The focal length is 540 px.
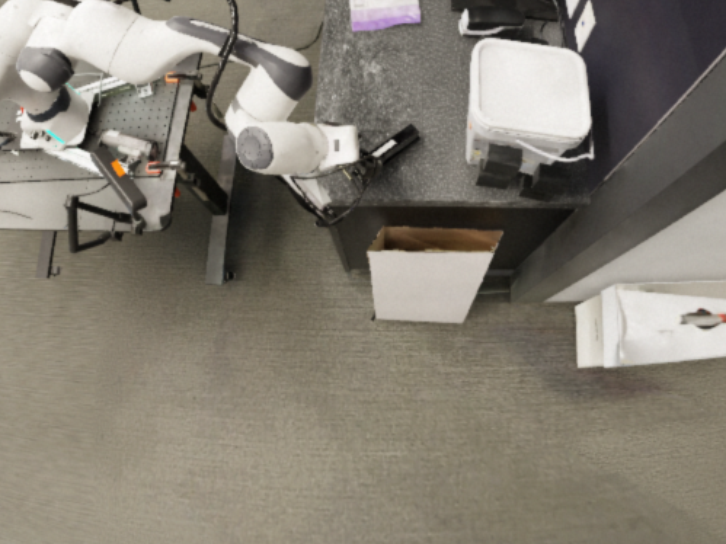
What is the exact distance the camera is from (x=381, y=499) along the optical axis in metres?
1.805

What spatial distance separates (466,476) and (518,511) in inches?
9.47

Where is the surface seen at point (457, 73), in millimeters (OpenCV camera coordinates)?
(217, -465, 1186)

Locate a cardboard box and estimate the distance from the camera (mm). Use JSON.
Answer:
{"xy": [397, 256], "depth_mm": 1352}

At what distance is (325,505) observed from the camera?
181.0cm

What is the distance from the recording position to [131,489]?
1.850 meters

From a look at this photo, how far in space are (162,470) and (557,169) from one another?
67.88 inches

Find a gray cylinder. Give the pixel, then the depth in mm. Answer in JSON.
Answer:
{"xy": [140, 144], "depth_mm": 1245}

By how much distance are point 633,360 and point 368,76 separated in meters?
1.104

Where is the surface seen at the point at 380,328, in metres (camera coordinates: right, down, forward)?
(0.062, 0.202, 1.935)

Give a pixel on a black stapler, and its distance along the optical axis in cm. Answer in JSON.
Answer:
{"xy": [403, 141], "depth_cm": 110.6}

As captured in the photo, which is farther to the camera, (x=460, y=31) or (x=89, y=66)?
(x=89, y=66)

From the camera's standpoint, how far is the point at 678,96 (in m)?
0.689

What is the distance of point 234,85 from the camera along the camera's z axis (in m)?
2.183

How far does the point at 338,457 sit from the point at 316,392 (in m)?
0.248

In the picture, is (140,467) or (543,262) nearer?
(543,262)

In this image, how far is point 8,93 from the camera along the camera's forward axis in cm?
97.9

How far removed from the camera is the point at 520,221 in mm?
1300

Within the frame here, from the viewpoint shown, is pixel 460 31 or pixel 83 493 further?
pixel 83 493

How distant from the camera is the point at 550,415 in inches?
72.16

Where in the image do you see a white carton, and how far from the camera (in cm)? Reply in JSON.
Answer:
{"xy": [684, 325], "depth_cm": 145.9}
